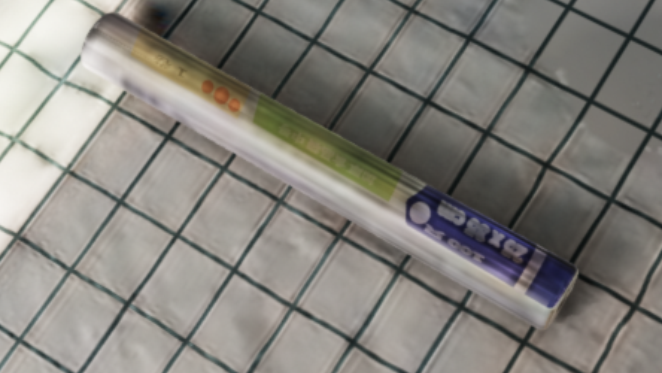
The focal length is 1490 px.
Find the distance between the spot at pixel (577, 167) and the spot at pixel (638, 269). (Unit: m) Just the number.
0.065
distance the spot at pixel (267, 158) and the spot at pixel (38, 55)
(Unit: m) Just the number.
0.165
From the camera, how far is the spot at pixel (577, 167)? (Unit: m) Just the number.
0.830
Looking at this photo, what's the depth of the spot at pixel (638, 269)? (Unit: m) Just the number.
0.806
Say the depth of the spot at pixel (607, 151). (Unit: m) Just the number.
0.833
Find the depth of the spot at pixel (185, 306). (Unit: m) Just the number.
0.807
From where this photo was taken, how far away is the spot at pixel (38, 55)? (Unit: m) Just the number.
0.872
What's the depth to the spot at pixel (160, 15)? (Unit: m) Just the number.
0.879
